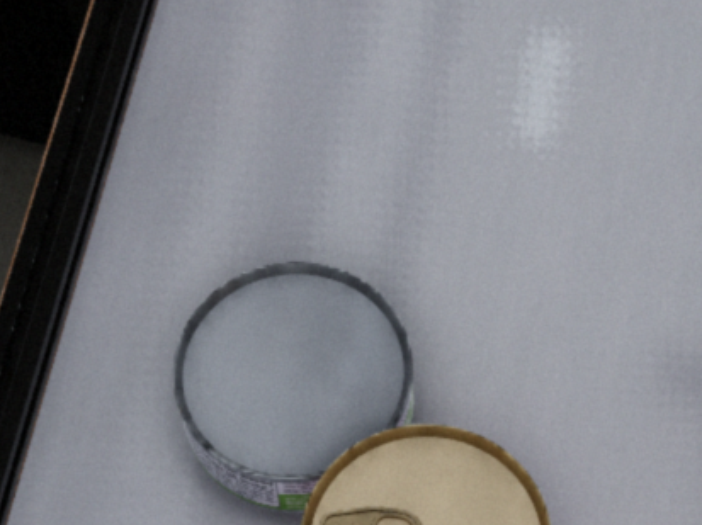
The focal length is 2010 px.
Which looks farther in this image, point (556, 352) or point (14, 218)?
point (14, 218)

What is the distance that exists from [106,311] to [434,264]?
0.126m

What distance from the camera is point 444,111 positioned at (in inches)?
31.58

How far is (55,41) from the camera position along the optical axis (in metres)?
1.578

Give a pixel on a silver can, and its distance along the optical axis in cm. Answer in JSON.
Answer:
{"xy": [249, 357], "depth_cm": 71.9}

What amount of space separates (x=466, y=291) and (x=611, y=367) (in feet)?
0.205

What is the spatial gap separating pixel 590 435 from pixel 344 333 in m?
0.099

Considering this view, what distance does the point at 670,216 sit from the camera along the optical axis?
77.5cm

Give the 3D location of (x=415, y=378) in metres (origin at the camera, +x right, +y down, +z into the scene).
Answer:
(0.024, 0.043, 0.748)

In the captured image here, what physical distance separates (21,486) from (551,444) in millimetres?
194

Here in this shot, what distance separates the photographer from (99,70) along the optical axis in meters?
0.801

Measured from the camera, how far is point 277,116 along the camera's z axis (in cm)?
80.4

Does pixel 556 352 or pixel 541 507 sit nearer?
pixel 541 507

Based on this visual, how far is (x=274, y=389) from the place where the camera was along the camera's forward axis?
71.3 cm

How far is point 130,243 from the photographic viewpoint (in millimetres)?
780

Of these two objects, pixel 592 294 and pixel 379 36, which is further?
pixel 379 36

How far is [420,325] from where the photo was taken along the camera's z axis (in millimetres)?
758

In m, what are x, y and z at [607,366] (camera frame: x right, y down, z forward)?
(0.096, 0.039, 0.747)
